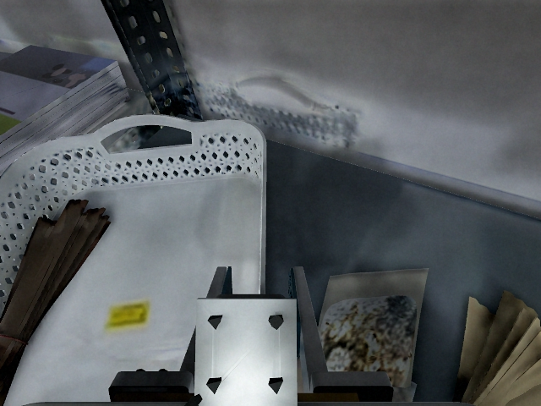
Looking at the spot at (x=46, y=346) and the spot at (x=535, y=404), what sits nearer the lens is the spot at (x=535, y=404).
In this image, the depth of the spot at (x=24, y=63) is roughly 46.6 cm.
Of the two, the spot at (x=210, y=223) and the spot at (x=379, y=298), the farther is the spot at (x=210, y=223).
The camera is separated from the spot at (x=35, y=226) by 33.2 cm.
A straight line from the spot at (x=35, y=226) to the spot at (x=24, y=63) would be 28.4 cm long.
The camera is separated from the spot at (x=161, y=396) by 10.5 cm.
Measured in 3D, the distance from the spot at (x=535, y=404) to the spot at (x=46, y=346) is 34.7 cm.
